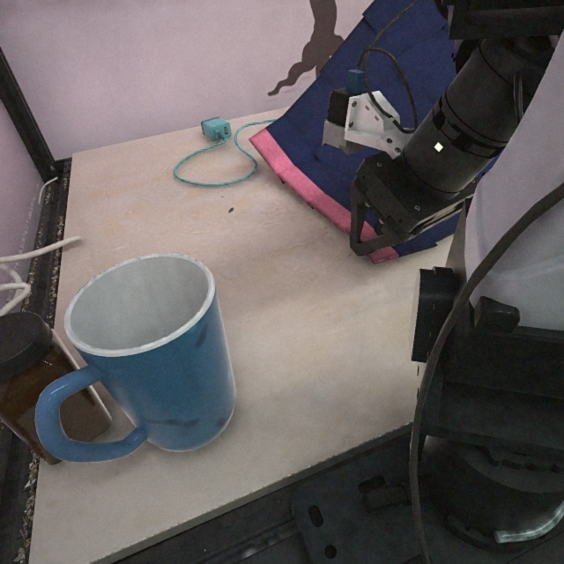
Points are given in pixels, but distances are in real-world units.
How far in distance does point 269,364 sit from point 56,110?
27.04 inches

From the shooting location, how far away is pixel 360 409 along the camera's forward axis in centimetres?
26.9

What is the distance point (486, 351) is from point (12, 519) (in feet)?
1.10

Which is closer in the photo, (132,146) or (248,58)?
(132,146)

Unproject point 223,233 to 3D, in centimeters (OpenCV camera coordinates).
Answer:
(-6.9, -5.6, 45.9)

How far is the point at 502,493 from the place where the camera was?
0.526ft

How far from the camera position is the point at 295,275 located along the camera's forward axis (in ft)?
1.27

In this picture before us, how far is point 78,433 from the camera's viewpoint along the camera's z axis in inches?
10.07

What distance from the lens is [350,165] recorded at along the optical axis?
1.682 ft

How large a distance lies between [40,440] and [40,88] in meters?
0.73

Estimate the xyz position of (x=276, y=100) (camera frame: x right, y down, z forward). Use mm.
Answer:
(-13, -398, 858)

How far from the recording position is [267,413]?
273 mm

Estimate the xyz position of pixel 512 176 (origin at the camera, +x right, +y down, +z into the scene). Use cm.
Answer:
(6.7, -3.1, 11.4)

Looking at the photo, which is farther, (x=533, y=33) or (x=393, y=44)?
(x=393, y=44)

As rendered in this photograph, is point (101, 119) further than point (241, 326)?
Yes

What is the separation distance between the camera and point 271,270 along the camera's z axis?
0.40 m

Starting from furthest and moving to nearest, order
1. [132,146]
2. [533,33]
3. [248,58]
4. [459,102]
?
[248,58] > [132,146] > [459,102] > [533,33]

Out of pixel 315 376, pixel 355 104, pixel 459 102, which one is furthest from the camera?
pixel 355 104

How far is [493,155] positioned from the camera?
0.890 feet

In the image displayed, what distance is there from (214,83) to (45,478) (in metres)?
0.76

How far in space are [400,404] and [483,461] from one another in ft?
0.34

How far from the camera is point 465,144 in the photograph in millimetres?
269

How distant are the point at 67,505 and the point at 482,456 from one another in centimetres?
23.6
